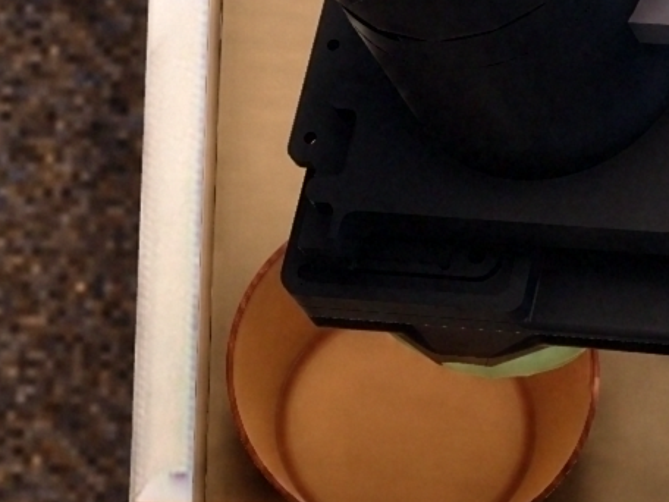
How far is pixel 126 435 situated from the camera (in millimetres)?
1605

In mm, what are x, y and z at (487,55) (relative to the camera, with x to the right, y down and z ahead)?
(27, -35, 874)

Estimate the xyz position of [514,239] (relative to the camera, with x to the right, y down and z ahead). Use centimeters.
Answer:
(3.4, -0.2, 92.3)

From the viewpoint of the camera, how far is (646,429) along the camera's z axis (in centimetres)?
114.7

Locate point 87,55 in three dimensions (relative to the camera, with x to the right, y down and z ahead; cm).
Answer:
(-8.3, -6.6, 165.1)

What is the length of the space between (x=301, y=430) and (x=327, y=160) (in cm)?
20.9

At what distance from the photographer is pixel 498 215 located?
3.006 feet

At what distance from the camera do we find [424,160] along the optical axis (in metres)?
0.926

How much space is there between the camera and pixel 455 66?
87.8 centimetres

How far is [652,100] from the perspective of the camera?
90.9 cm

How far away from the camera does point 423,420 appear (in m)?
1.142

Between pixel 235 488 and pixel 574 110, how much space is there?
0.263 meters

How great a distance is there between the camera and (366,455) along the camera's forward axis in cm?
113.9

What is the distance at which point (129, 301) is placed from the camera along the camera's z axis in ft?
5.317
